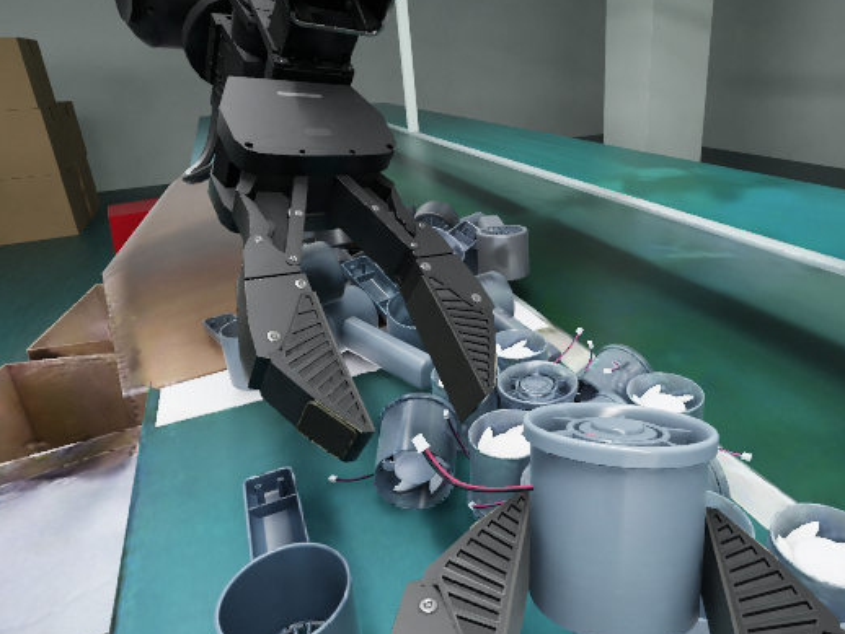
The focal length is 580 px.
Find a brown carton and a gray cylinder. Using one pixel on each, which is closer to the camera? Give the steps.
Brown carton: pixel (56, 475), depth ≈ 83.7 cm
Gray cylinder: pixel (596, 564), depth ≈ 16.1 cm
Comparison: 16.1 < 83.7
Closer to the camera: gray cylinder
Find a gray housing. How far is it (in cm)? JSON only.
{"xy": [283, 605], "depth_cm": 30.5}
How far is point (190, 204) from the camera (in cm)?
129.3
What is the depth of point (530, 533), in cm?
18.3
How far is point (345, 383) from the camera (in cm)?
21.7
